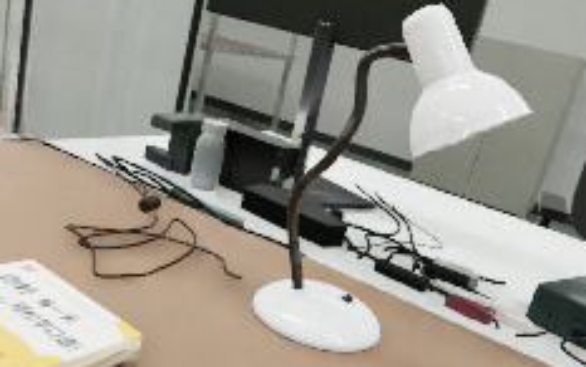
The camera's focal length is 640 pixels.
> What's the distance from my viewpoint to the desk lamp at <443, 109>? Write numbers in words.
Five hundred sixty-six millimetres
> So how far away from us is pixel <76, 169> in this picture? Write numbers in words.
One thousand forty-seven millimetres
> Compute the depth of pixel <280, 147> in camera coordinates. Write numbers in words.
One thousand eighty-seven millimetres
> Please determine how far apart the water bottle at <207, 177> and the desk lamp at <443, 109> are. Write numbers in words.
Six hundred millimetres
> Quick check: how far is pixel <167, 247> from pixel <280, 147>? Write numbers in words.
Three hundred thirty-seven millimetres
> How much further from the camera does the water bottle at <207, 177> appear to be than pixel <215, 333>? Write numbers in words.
Four hundred sixty-six millimetres
